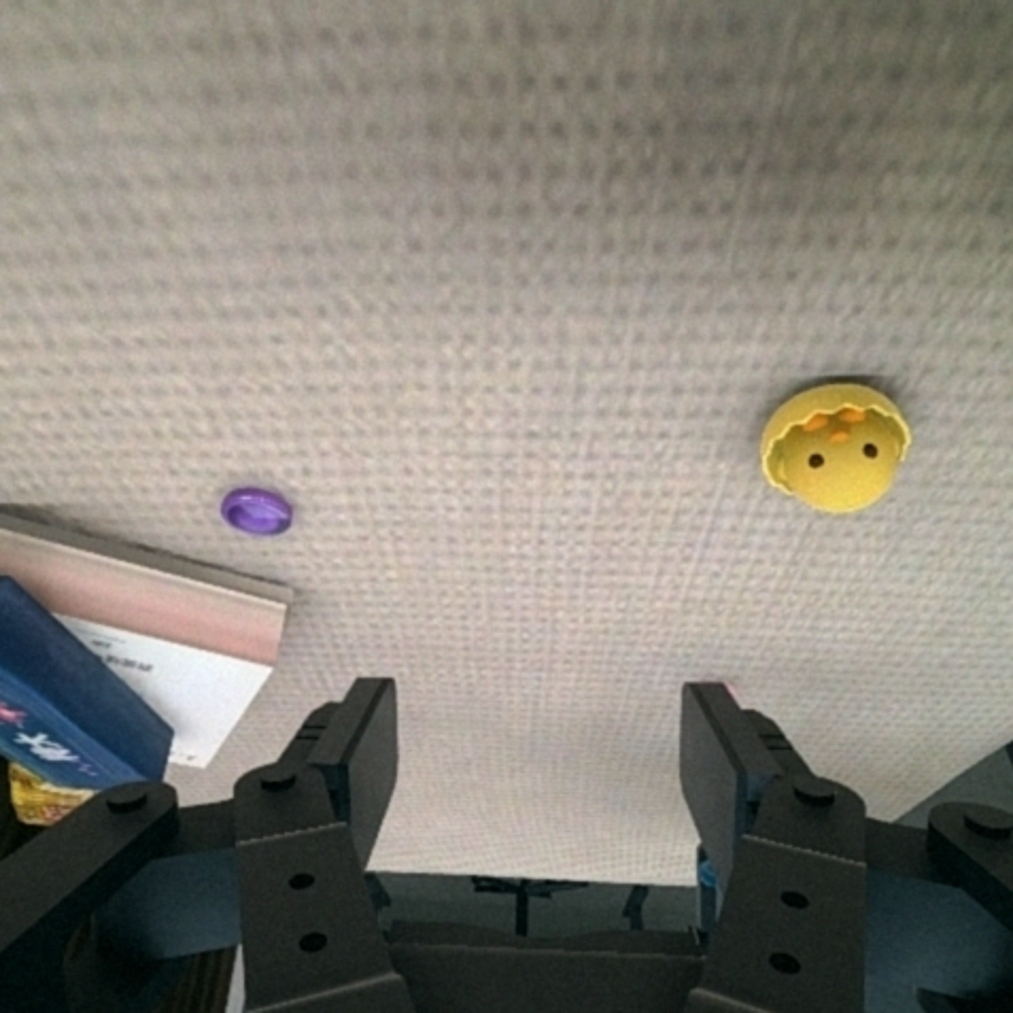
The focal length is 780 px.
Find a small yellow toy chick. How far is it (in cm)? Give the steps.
Pixel: (820, 459)
Endpoints: (800, 497), (878, 419)
Apparent size = √((878 − 800)² + (497 − 419)²) = 110 px
Actual size ≈ 3.5 cm
Distance from the camera = focal length × actual size ÷ apparent size = 780 × 3.5 ÷ 110 = 24.8 cm
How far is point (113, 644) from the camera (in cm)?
35.6
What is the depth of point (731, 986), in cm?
6.3
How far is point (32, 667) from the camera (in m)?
0.322
